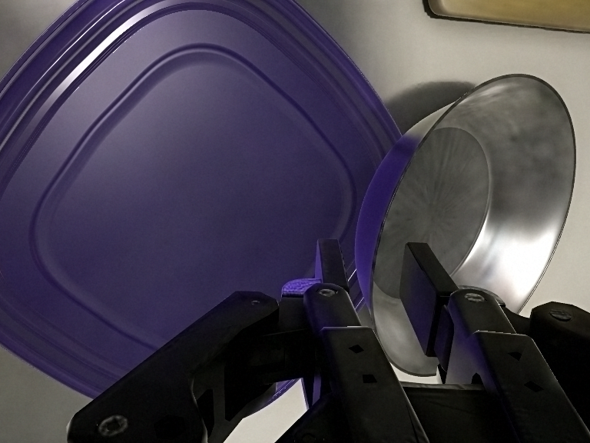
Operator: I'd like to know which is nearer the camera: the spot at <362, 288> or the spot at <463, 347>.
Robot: spot at <463, 347>
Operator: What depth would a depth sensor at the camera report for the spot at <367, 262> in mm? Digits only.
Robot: 181
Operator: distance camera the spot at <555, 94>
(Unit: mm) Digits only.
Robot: 207
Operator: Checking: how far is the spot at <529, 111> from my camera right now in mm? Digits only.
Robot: 218
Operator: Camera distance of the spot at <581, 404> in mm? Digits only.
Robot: 124
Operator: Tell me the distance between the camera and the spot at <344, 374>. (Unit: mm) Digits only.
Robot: 89
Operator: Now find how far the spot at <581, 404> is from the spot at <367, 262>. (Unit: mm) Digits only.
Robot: 78
